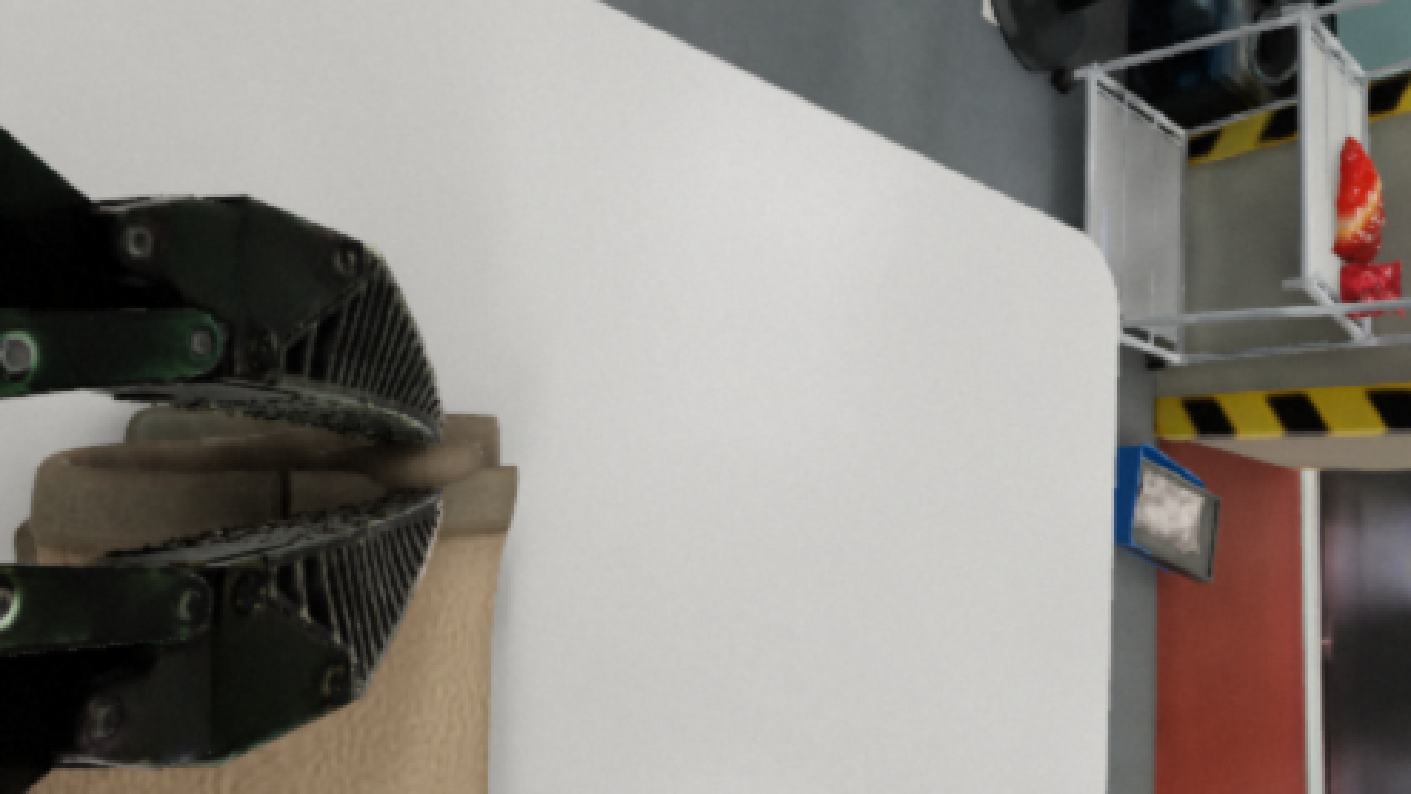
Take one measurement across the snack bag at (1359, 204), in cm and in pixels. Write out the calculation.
Physical size ≈ 20.8 cm
Endpoints: (1356, 262), (1363, 148)
Apparent size = √((1363 − 1356)² + (262 − 148)²) = 114 px
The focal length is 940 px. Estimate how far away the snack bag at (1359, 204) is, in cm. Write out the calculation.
Distance from the camera = focal length × physical size / apparent size = 940 × 20.8 / 114 = 171.5 cm
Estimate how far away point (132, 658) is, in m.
0.107
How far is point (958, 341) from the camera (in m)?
0.394
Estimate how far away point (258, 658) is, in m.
0.124
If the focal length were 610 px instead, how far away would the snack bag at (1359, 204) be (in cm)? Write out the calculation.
Distance from the camera = focal length × physical size / apparent size = 610 × 20.8 / 114 = 111.3 cm
